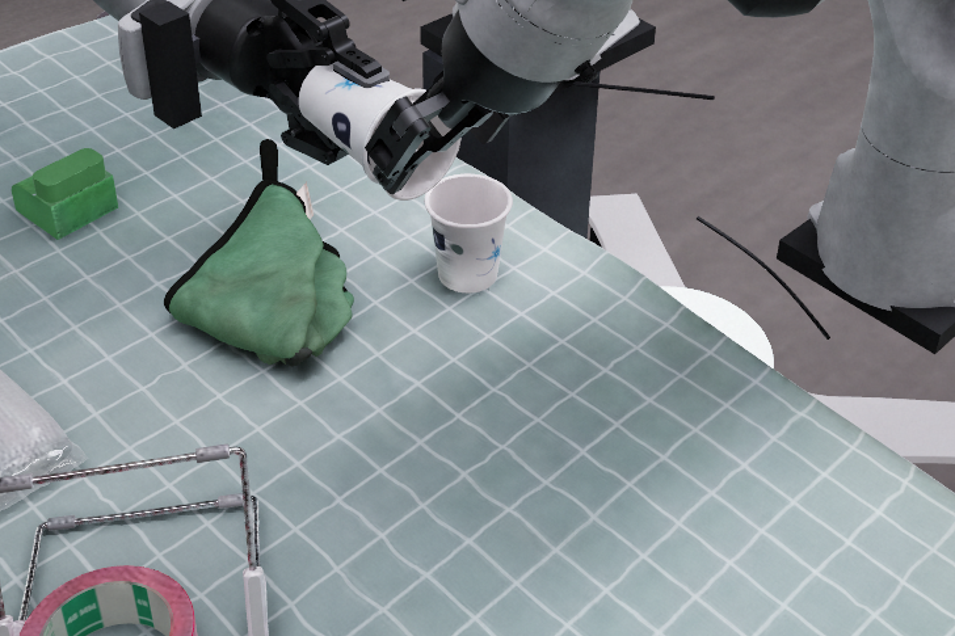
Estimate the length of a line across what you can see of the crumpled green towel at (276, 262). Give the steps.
True size ≈ 13.1 cm
Edge pixels: (225, 230), (351, 309)
Size in pixels = sqrt((351 - 225)^2 + (309 - 230)^2) = 149 px
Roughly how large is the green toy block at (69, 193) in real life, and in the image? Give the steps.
True size ≈ 8.4 cm
Edge pixels: (24, 216), (110, 174)
Size in pixels = sqrt((110 - 24)^2 + (216 - 174)^2) = 96 px
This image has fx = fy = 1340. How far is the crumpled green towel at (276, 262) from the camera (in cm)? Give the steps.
Depth = focal length * true size / size in pixels = 1340 * 13.1 / 149 = 117.8 cm
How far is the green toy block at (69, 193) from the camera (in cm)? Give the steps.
Depth = focal length * true size / size in pixels = 1340 * 8.4 / 96 = 117.2 cm
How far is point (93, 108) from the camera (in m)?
1.348
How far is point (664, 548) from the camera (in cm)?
95.2
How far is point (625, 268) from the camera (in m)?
1.197
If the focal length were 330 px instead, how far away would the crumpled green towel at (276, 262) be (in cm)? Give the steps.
Depth = focal length * true size / size in pixels = 330 * 13.1 / 149 = 29.0 cm
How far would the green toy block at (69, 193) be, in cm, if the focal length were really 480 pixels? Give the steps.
Depth = focal length * true size / size in pixels = 480 * 8.4 / 96 = 42.0 cm
